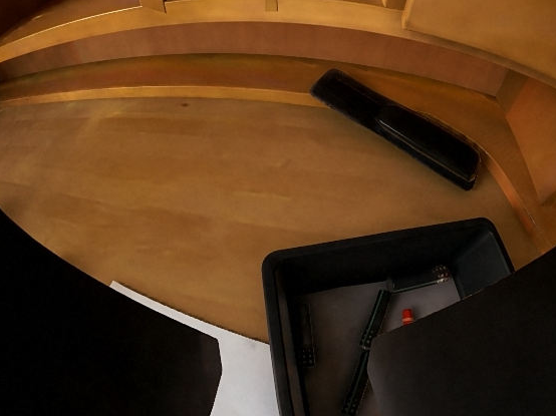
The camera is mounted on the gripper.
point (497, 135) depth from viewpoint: 27.3cm
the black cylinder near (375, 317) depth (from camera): 18.6cm
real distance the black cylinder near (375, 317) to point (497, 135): 26.2cm
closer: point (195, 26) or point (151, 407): point (151, 407)
